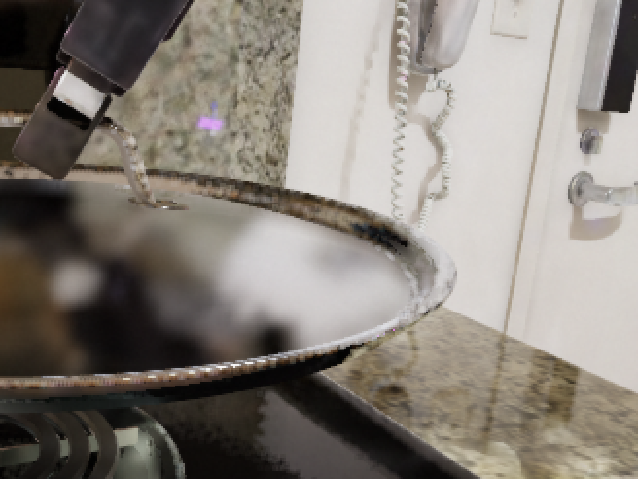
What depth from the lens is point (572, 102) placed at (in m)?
1.208

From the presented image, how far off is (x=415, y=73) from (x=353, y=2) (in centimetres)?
11.2

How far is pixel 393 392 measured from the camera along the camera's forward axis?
21.56 inches

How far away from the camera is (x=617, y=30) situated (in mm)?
1168

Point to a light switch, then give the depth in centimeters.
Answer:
[506, 4], 108.2 centimeters

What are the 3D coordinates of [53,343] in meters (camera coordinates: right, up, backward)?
(-0.069, -0.027, -0.218)

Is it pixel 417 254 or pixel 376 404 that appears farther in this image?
pixel 376 404

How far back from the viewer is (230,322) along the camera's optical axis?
0.807ft

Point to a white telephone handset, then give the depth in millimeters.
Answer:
[460,0], 941 millimeters

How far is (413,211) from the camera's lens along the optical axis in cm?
108.6

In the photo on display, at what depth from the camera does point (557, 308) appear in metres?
1.303

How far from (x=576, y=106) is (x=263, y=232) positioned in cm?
97.9

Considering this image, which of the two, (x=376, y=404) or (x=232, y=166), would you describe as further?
(x=232, y=166)

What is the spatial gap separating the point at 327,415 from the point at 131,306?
15.3cm

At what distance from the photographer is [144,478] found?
31.2cm

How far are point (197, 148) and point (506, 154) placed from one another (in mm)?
474

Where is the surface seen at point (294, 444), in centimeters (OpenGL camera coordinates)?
(-1.0, -8.3, -34.3)

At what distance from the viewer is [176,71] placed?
32.94 inches

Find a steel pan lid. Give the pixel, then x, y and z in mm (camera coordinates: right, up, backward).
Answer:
(34, 287), at (-82, -14, -242)

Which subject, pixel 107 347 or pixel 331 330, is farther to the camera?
pixel 331 330
